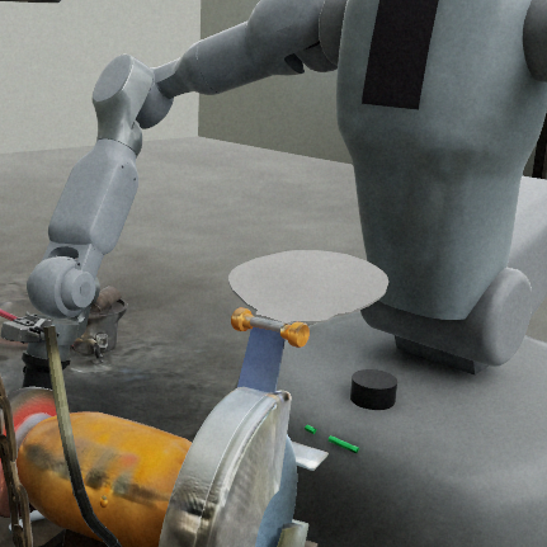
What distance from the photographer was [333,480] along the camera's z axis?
96.7 centimetres

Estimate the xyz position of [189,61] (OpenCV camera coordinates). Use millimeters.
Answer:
(-130, -328, 1179)

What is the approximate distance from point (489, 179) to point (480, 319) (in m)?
0.196

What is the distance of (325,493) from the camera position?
3.197 ft

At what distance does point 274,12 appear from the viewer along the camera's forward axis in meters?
1.068

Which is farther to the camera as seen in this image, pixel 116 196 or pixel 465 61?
pixel 116 196

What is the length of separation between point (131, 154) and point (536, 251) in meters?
0.653

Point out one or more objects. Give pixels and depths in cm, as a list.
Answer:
- grinder eye shield (289, 284): 63.5 cm
- cord (65, 421): 34.6 cm
- brown chain (23, 545): 53.4 cm

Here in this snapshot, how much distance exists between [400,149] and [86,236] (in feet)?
1.647

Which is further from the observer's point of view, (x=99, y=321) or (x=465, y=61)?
(x=99, y=321)

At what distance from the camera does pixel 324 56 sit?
1092 millimetres

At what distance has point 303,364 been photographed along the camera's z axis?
1134mm

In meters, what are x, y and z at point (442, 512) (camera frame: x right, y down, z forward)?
(0.193, 0.273, 0.901)

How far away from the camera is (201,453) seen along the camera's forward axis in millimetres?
538

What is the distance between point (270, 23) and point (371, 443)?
58.3 centimetres

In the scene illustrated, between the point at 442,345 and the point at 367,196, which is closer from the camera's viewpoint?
the point at 367,196

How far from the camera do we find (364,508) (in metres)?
0.941

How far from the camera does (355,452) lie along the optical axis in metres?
0.953
